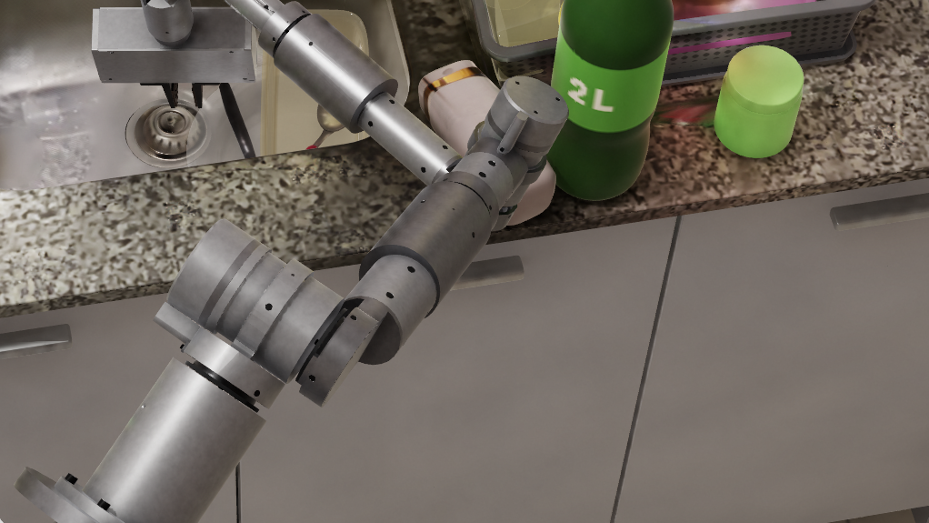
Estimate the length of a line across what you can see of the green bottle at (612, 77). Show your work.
Actual size ≈ 9.5 cm
Endpoints: (552, 69), (660, 85)
Size in the image = sqrt((660 - 552)^2 + (85 - 69)^2) = 109 px
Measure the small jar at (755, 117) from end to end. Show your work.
Actual size ≈ 10.6 cm
Endpoints: (746, 157), (772, 46)
Size in the image = sqrt((772 - 746)^2 + (157 - 46)^2) = 114 px
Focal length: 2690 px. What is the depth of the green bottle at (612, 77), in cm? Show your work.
Distance from the camera = focal length * actual size / size in the image = 2690 * 9.5 / 109 = 234.4 cm
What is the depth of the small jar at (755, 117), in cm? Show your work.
Distance from the camera = focal length * actual size / size in the image = 2690 * 10.6 / 114 = 250.1 cm
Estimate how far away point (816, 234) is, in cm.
261.9
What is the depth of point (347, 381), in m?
2.66
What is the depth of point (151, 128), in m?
2.70
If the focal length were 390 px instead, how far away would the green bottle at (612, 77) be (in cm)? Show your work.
Distance from the camera = focal length * actual size / size in the image = 390 * 9.5 / 109 = 34.0 cm
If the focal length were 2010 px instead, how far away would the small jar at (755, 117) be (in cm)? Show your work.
Distance from the camera = focal length * actual size / size in the image = 2010 * 10.6 / 114 = 186.9 cm
